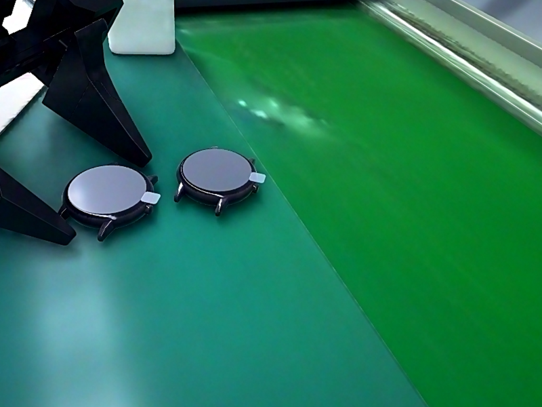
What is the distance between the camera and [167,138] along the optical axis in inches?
11.65

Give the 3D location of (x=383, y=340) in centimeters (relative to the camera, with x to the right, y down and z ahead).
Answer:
(5.3, 6.4, 21.2)

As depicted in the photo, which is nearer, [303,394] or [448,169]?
[303,394]

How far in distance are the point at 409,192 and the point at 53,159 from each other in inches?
8.73

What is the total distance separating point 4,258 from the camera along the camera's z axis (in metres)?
0.209

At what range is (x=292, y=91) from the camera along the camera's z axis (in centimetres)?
38.1

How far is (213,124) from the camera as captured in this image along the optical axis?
314 millimetres

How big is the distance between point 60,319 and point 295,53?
0.332m

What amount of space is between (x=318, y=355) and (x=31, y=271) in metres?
0.135

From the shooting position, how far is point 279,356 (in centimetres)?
18.9

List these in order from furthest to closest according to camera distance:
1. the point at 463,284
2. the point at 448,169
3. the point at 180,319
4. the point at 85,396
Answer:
the point at 448,169, the point at 463,284, the point at 180,319, the point at 85,396

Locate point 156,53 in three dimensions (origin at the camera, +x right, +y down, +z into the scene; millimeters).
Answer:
(-95, -123, 379)

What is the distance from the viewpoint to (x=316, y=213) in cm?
27.2

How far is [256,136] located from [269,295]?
0.146 m

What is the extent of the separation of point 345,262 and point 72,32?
0.654 feet

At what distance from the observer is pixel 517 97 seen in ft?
1.320

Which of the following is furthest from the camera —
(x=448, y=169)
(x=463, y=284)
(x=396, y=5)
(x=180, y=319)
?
(x=396, y=5)

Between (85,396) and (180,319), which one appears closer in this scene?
(85,396)

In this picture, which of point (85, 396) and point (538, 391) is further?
point (538, 391)

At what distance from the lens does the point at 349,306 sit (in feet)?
0.698

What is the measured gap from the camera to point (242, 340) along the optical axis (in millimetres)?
192

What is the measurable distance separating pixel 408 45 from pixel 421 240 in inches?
11.61

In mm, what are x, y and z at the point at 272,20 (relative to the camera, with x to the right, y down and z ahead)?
(1, -196, 495)
